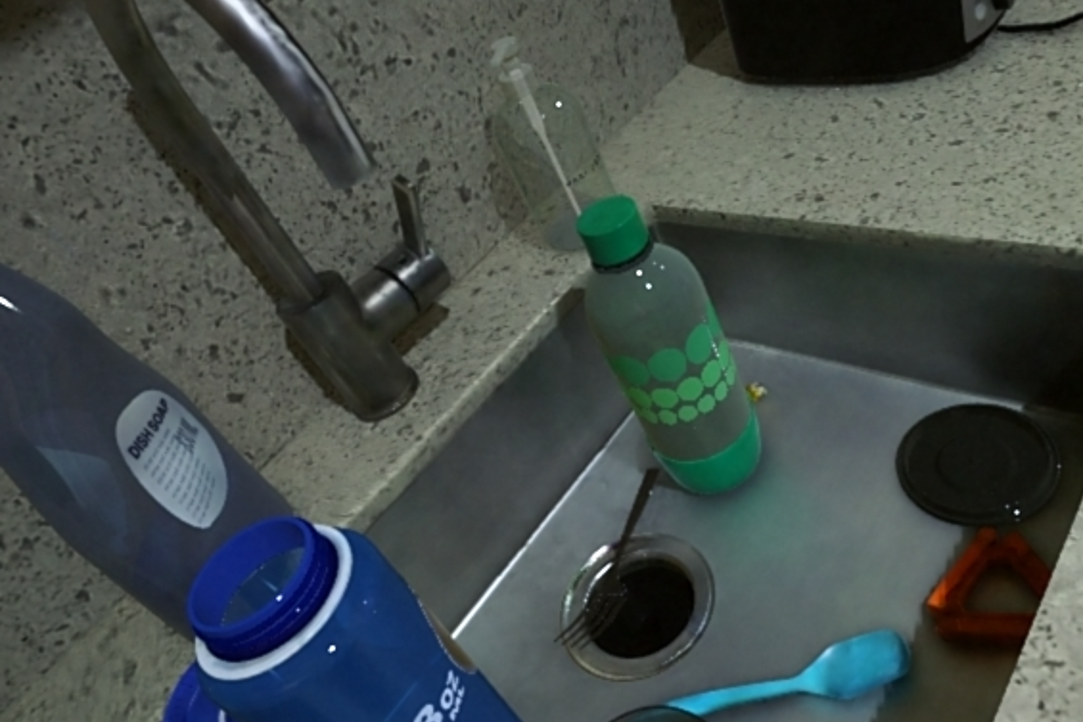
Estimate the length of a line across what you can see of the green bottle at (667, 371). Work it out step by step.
Actual span ≈ 8.2 cm
Edge pixels: (623, 391), (728, 345)
Span in the image = √((728 - 623)² + (391 - 345)²) = 115 px
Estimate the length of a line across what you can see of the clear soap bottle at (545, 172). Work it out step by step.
Actual span ≈ 7.2 cm
Edge pixels: (517, 186), (597, 148)
Span in the image = √((597 - 517)² + (186 - 148)²) = 89 px
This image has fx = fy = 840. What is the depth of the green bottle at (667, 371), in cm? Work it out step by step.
Depth = focal length × actual span / span in the image = 840 × 8.2 / 115 = 59.9 cm
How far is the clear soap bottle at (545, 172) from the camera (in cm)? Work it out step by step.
Depth = focal length × actual span / span in the image = 840 × 7.2 / 89 = 68.0 cm
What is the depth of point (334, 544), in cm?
38.7
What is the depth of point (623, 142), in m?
0.840
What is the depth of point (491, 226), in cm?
76.3
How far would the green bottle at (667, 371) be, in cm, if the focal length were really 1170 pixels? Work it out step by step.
Depth = focal length × actual span / span in the image = 1170 × 8.2 / 115 = 83.4 cm
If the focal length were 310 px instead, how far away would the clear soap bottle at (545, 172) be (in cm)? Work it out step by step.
Depth = focal length × actual span / span in the image = 310 × 7.2 / 89 = 25.1 cm
